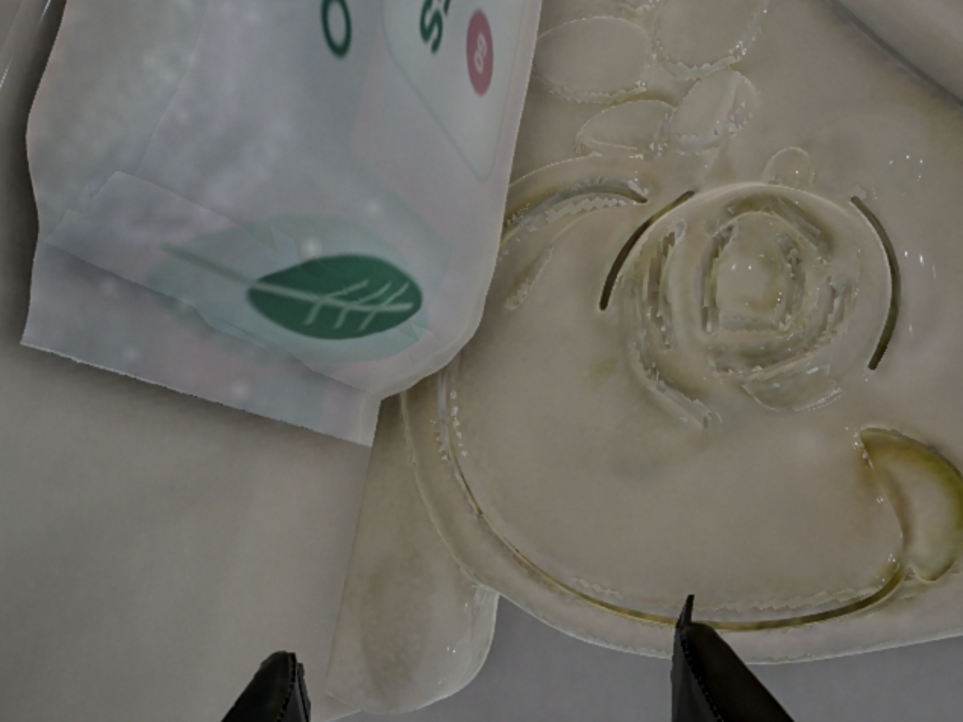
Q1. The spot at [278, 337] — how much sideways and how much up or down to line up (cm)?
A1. The offset is 3.9 centimeters to the left and 0.7 centimeters up.

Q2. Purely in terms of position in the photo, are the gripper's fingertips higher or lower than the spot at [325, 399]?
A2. The gripper's fingertips are lower in the photo.

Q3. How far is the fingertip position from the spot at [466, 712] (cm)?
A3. The spot at [466, 712] is 17.2 centimeters away.

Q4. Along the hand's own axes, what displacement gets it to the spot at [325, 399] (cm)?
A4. The hand-frame displacement from the fingertips to the spot at [325, 399] is 3.5 centimeters to the left, 1.8 centimeters down and 8.6 centimeters forward.

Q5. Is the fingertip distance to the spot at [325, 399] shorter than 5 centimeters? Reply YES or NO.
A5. NO.

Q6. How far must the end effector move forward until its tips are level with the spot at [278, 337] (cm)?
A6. It's 7.1 centimeters.

